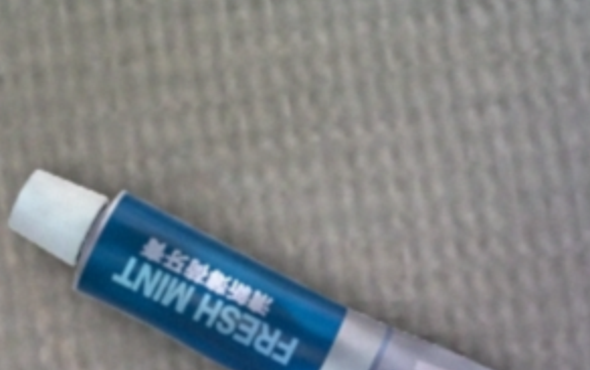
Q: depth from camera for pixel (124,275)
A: 0.402 m.
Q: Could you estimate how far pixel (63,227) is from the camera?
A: 0.406 m.
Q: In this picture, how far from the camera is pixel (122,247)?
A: 0.402 m.
